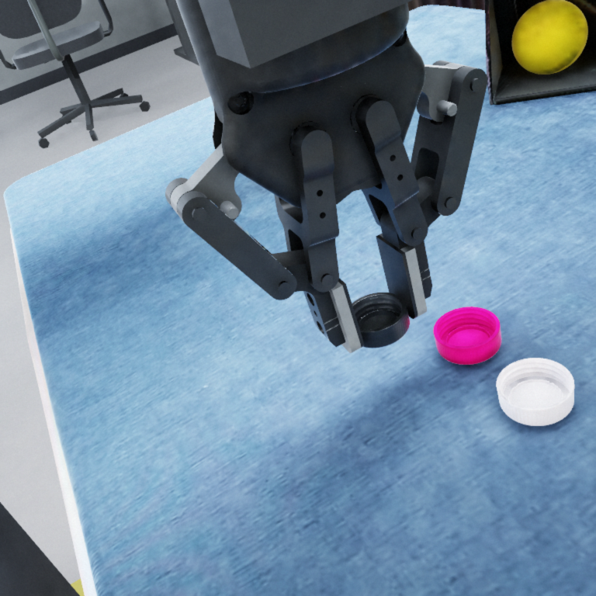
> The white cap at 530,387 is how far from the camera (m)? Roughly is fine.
0.30 meters
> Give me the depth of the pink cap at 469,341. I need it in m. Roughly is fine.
0.33 meters
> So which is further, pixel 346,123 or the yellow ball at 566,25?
the yellow ball at 566,25
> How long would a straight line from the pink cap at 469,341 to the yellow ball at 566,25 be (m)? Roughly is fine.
0.35 meters
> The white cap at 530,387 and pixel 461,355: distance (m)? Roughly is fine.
0.04 meters
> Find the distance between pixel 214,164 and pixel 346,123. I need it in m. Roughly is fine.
0.05 meters
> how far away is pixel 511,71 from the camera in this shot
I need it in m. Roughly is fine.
0.61 meters
